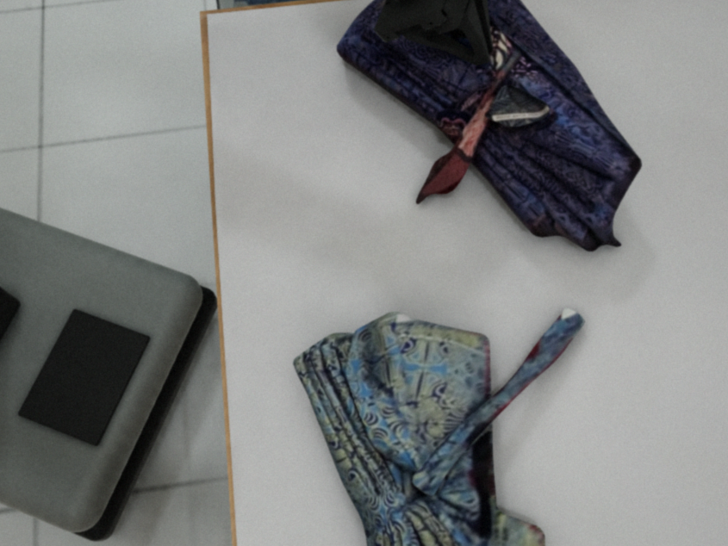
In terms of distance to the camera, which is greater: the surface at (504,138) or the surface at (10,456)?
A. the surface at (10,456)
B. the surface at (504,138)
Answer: A
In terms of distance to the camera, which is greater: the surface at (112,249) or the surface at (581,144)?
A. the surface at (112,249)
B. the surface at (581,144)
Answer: A
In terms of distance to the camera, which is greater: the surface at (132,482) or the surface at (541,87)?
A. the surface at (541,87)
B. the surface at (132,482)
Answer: B
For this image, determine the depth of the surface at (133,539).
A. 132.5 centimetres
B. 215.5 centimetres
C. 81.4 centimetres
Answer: A
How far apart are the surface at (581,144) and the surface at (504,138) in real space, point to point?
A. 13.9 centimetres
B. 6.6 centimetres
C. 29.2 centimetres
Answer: B
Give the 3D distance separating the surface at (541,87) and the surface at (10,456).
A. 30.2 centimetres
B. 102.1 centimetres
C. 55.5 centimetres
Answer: B
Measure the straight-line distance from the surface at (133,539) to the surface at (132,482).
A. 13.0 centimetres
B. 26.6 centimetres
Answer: A
